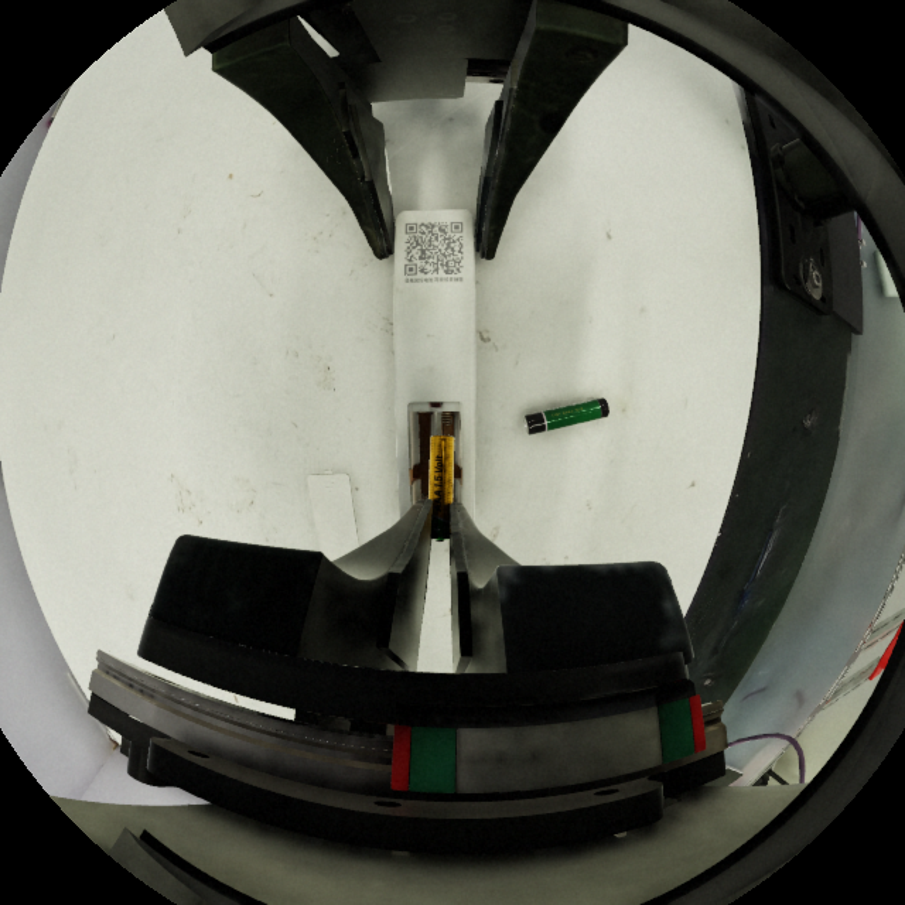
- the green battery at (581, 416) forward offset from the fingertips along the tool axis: 4 cm
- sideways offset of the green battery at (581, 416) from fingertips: 7 cm to the right
